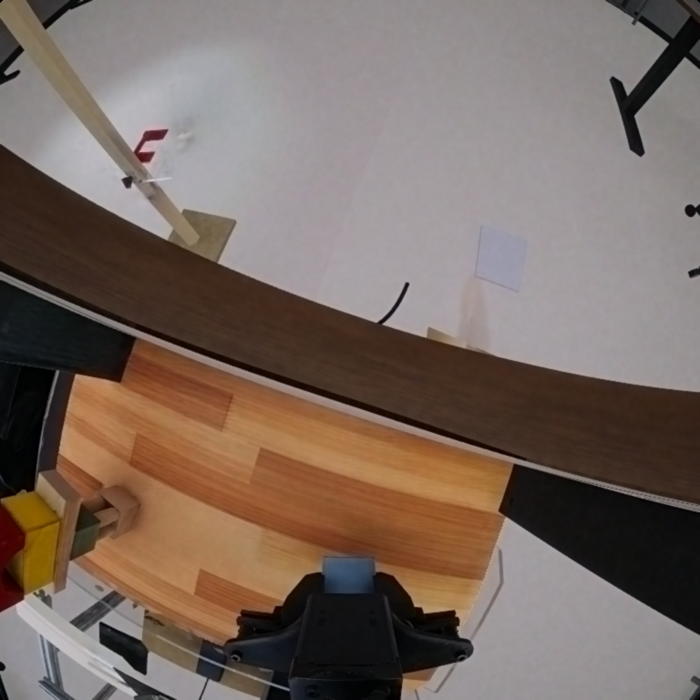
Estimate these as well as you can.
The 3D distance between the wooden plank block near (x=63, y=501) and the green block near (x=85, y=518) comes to 44 millimetres.
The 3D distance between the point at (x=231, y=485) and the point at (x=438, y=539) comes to 162 millimetres.
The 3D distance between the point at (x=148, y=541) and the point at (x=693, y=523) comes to 349 millimetres.
